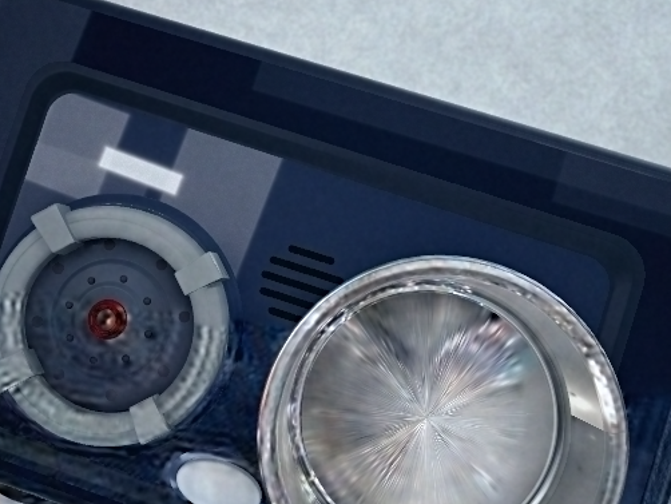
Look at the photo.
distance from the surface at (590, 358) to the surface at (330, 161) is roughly 0.104 metres
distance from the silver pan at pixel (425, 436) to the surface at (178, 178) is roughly 0.121 metres
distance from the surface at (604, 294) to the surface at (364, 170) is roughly 0.091 metres
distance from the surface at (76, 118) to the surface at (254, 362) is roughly 0.107 metres
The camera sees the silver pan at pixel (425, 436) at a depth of 0.188 metres.
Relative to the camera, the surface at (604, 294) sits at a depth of 0.202 metres.
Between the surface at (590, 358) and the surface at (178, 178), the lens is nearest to the surface at (590, 358).
